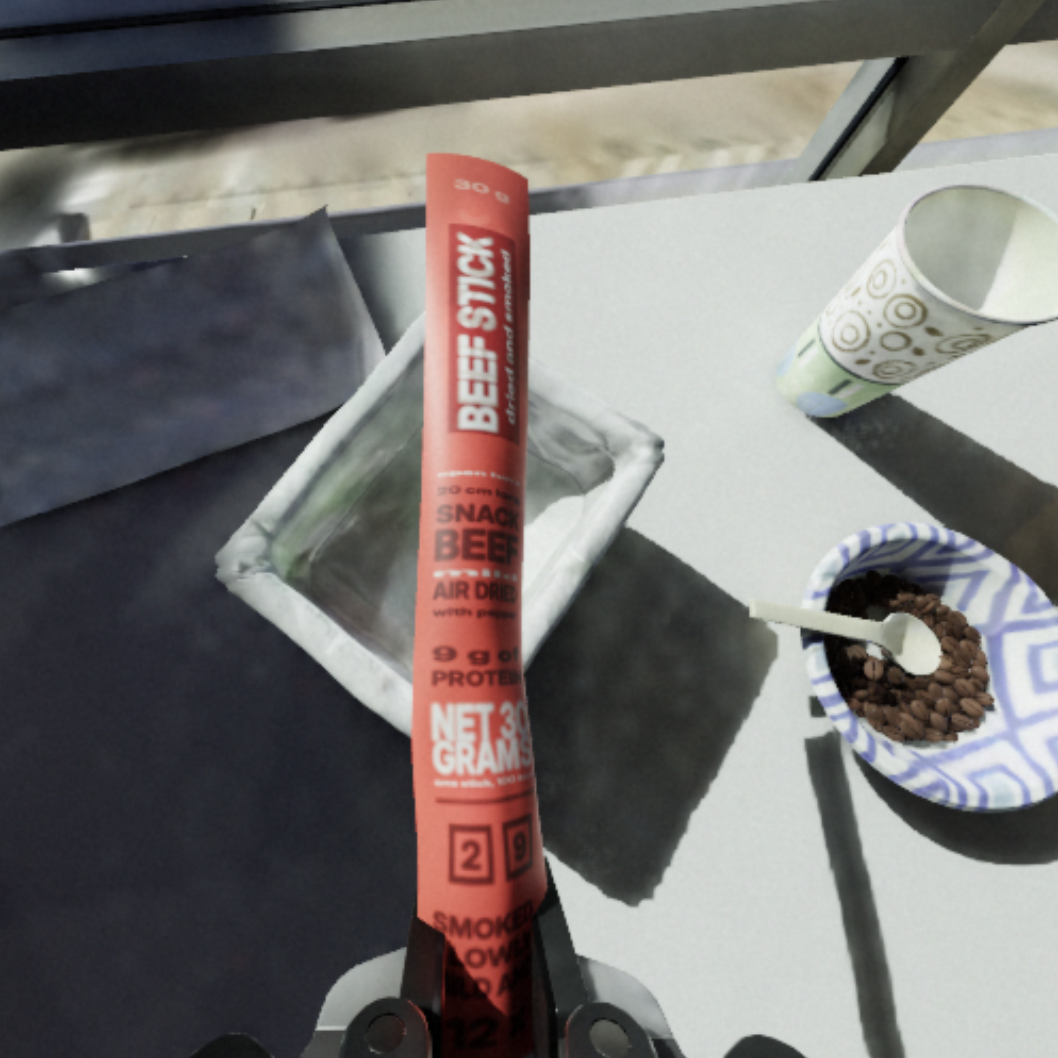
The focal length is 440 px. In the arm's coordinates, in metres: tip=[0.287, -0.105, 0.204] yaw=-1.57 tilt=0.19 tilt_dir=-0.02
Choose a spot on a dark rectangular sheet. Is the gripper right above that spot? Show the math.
Dark rectangular sheet: at (305, 313)
Where the gripper would land: (472, 748)
Error right in the image ≈ -0.125 m
Error up in the image ≈ 0.301 m
Image right, in the arm's axes = (cos(yaw), sin(yaw)) = (cos(-1.57), sin(-1.57)) = (0.001, -1.000)
Image up, in the arm's axes = (-sin(yaw), cos(yaw)) = (1.000, 0.001)
Move = error right * image right + error up * image up = -0.125 * (0.001, -1.000) + 0.301 * (1.000, 0.001) = (0.301, 0.125) m
Target = tip + move = (0.287, -0.105) + (0.301, 0.125) = (0.588, 0.020) m
Length of the move = sqrt(0.301^2 + 0.125^2) = 0.326 m
Lined up (within 0.02 m)? 0.326 >= 0.02, so no
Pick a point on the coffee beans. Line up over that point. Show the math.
Coffee beans: at (924, 716)
Where the gripper would land: (472, 748)
Error right in the image ≈ 0.261 m
Error up in the image ≈ 0.019 m
Image right, in the arm's axes = (cos(yaw), sin(yaw)) = (cos(-1.57), sin(-1.57)) = (0.001, -1.000)
Image up, in the arm's axes = (-sin(yaw), cos(yaw)) = (1.000, 0.001)
Move = error right * image right + error up * image up = 0.261 * (0.001, -1.000) + 0.019 * (1.000, 0.001) = (0.019, -0.261) m
Target = tip + move = (0.287, -0.105) + (0.019, -0.261) = (0.306, -0.366) m
Length of the move = sqrt(0.019^2 + (-0.261)^2) = 0.262 m
Lined up already (within 0.02 m)? 0.262 >= 0.02, so no
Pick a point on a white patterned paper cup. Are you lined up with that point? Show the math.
White patterned paper cup: at (912, 284)
Where the gripper would land: (472, 748)
Error right in the image ≈ 0.219 m
Error up in the image ≈ 0.231 m
Image right, in the arm's axes = (cos(yaw), sin(yaw)) = (cos(-1.57), sin(-1.57)) = (0.001, -1.000)
Image up, in the arm's axes = (-sin(yaw), cos(yaw)) = (1.000, 0.001)
Move = error right * image right + error up * image up = 0.219 * (0.001, -1.000) + 0.231 * (1.000, 0.001) = (0.231, -0.219) m
Target = tip + move = (0.287, -0.105) + (0.231, -0.219) = (0.518, -0.324) m
Length of the move = sqrt(0.231^2 + (-0.219)^2) = 0.318 m
Lined up (within 0.02 m)? 0.318 >= 0.02, so no
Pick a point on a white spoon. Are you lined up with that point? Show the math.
White spoon: at (912, 633)
Where the gripper would land: (472, 748)
Error right in the image ≈ 0.273 m
Error up in the image ≈ 0.065 m
Image right, in the arm's axes = (cos(yaw), sin(yaw)) = (cos(-1.57), sin(-1.57)) = (0.001, -1.000)
Image up, in the arm's axes = (-sin(yaw), cos(yaw)) = (1.000, 0.001)
Move = error right * image right + error up * image up = 0.273 * (0.001, -1.000) + 0.065 * (1.000, 0.001) = (0.065, -0.273) m
Target = tip + move = (0.287, -0.105) + (0.065, -0.273) = (0.352, -0.378) m
Length of the move = sqrt(0.065^2 + (-0.273)^2) = 0.281 m
Lined up (within 0.02 m)? 0.281 >= 0.02, so no
